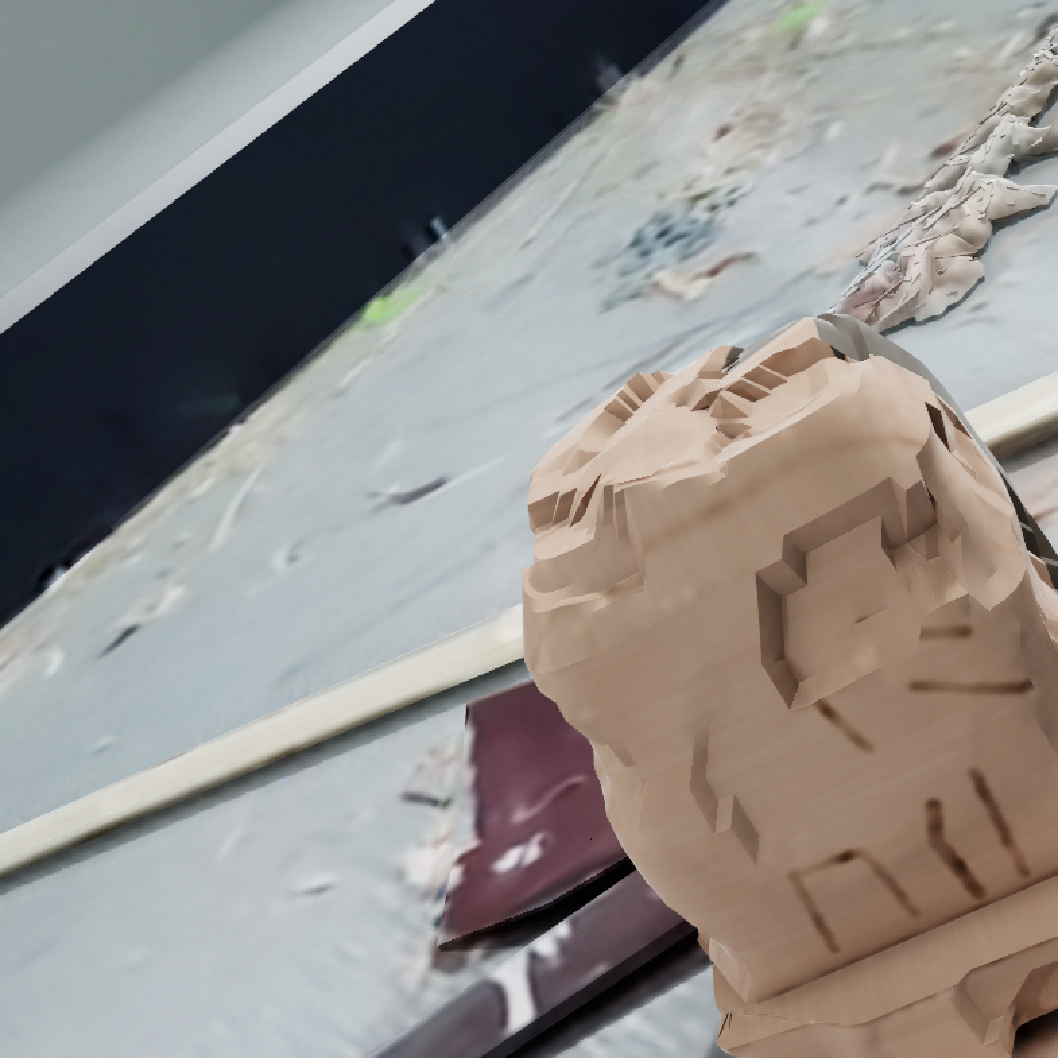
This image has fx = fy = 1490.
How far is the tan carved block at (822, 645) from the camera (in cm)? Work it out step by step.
True size ≈ 8.8 cm
Edges: (683, 369), (1016, 1029)
Apparent size = sqrt((1016 - 683)^2 + (1029 - 369)^2) = 739 px
Depth = focal length * true size / apparent size = 1490 * 8.8 / 739 = 17.7 cm
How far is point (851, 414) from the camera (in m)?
0.158
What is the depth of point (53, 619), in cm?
66.7
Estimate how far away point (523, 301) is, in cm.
65.3
